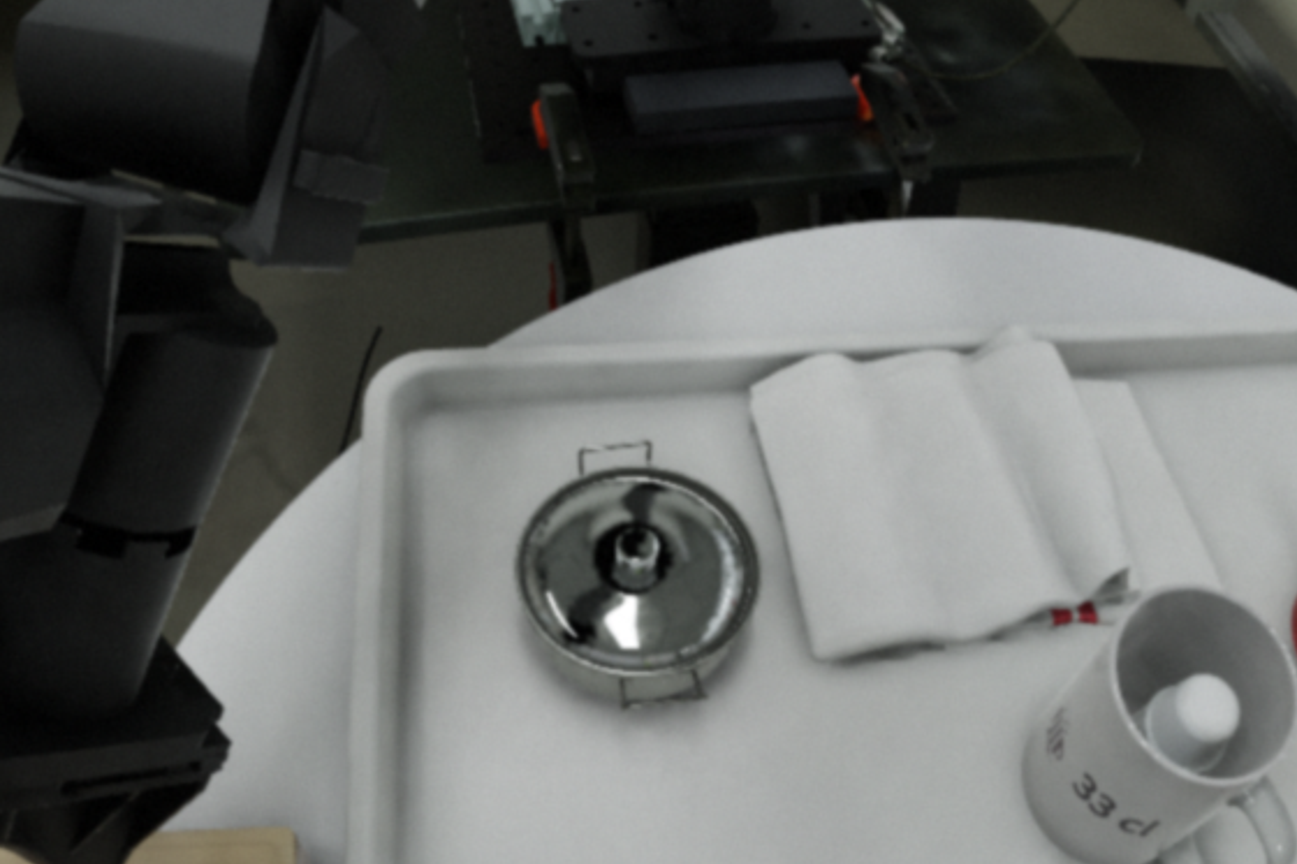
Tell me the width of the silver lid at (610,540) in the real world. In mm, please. Roughly 93 millimeters
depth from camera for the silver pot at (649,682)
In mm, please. Roughly 433 millimeters
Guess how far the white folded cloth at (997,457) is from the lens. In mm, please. Roughly 490 millimeters
